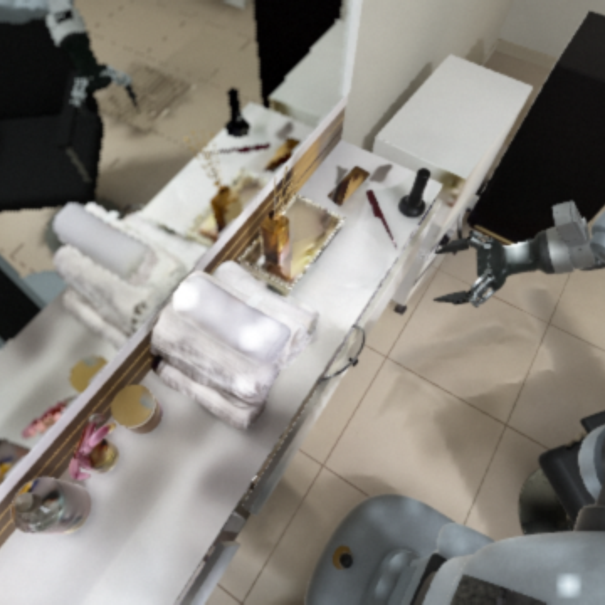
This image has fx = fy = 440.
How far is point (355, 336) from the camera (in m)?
0.967
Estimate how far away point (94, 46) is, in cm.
45.5
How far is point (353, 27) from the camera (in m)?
0.925
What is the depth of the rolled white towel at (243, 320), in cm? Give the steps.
Real size ≈ 20.4 cm
Opposite edges: (181, 285), (285, 345)
Apparent size = √((285 − 181)² + (345 − 285)²) = 120 px
Distance = focal length × real size / apparent size = 440 × 20.4 / 120 = 74.8 cm
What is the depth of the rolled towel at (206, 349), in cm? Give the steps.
Real size ≈ 23.6 cm
Opposite edges: (154, 318), (268, 388)
Apparent size = √((268 − 154)² + (388 − 318)²) = 134 px
Distance = focal length × real size / apparent size = 440 × 23.6 / 134 = 77.5 cm
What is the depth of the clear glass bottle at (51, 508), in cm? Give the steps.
Real size ≈ 8.5 cm
Opposite edges: (51, 477), (51, 533)
Apparent size = 533 − 477 = 56 px
Distance = focal length × real size / apparent size = 440 × 8.5 / 56 = 66.8 cm
